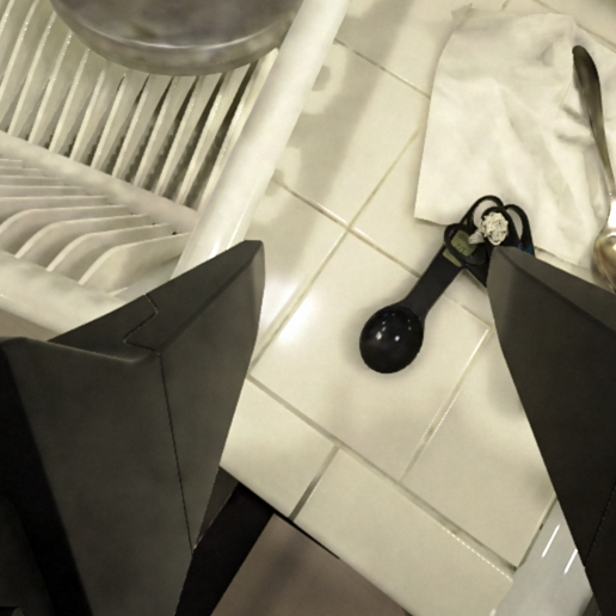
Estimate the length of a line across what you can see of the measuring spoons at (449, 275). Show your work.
Physical span ≈ 13.6 cm
Edge pixels: (360, 353), (525, 211)
Span in pixels = √((525 − 360)² + (353 − 211)²) = 218 px
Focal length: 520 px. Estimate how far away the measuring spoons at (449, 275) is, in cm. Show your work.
Distance = focal length × physical span ÷ span in pixels = 520 × 13.6 ÷ 218 = 32.4 cm
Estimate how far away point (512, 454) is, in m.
0.307
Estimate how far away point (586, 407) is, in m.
0.074
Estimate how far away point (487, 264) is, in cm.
32.2
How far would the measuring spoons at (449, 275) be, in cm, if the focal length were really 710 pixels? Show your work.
Distance = focal length × physical span ÷ span in pixels = 710 × 13.6 ÷ 218 = 44.3 cm
